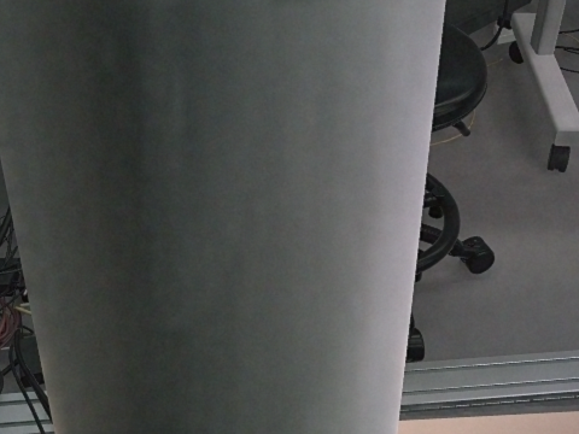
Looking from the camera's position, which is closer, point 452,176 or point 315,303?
point 315,303

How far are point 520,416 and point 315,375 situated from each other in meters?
0.439

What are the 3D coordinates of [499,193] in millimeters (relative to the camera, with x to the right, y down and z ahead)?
(420, -47, 1630)

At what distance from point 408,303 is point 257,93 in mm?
15

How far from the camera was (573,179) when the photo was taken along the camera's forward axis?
166.6cm

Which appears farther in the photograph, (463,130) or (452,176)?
(452,176)

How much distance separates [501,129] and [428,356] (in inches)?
27.08

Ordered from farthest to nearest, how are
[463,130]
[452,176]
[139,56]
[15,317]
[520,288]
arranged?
[452,176] → [520,288] → [15,317] → [463,130] → [139,56]

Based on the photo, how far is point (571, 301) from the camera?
1.403 meters

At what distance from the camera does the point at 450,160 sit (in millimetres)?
1713

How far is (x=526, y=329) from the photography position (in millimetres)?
1355

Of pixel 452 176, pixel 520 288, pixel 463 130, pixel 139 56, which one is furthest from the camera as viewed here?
pixel 452 176

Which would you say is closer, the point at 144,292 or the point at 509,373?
the point at 144,292

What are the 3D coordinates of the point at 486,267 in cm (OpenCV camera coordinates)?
(34.9, 8.9, 144.6)

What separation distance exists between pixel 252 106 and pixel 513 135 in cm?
183.3

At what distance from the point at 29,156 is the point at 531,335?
54.77 inches

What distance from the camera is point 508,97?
190.3 cm

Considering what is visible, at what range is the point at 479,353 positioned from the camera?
131.5cm

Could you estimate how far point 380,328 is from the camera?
0.035 meters

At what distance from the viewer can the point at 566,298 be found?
1410 mm

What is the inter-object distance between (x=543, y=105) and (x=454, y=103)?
0.688 metres

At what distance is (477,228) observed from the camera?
1.549 m

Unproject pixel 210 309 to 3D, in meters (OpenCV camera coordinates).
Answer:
(-0.003, 0.003, 0.030)
